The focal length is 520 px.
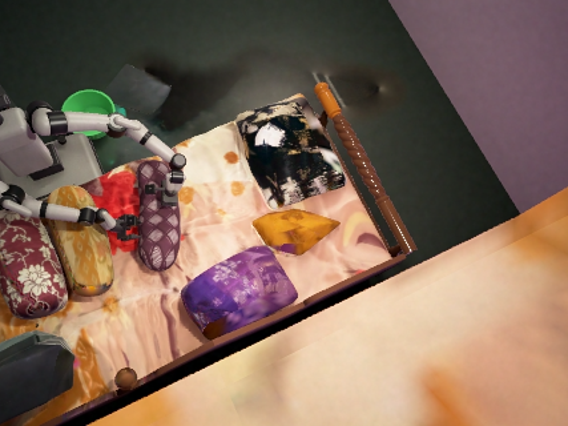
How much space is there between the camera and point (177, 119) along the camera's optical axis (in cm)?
305.6

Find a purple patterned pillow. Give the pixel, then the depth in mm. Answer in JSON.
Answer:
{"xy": [248, 273], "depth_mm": 2258}

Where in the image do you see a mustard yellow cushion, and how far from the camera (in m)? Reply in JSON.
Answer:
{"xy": [299, 237], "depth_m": 2.363}

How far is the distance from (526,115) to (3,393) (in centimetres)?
271.7

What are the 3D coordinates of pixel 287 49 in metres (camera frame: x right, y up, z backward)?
(0.025, 1.032, -3.289)

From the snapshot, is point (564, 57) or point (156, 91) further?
point (156, 91)

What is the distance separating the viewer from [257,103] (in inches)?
123.86

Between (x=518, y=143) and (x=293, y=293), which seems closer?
(x=293, y=293)

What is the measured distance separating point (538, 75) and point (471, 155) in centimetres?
71.4

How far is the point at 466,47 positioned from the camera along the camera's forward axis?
9.738ft

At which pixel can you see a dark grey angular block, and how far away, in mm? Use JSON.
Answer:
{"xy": [7, 388], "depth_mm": 1887}

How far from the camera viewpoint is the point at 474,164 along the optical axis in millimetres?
3172

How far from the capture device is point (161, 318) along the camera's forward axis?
2.267 m

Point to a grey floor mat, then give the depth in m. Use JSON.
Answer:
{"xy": [136, 96], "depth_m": 3.070}

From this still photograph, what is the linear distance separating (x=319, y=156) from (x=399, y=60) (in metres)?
1.295

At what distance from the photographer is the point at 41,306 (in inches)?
82.54

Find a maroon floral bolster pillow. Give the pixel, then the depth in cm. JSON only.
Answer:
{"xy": [28, 286], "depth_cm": 208.4}

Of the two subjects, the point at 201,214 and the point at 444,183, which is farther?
the point at 444,183

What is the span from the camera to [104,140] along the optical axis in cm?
296.6

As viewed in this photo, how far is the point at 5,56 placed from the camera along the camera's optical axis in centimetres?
306.6

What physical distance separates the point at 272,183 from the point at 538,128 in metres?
1.446

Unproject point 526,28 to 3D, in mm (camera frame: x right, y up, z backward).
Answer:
(1181, 899, -2521)
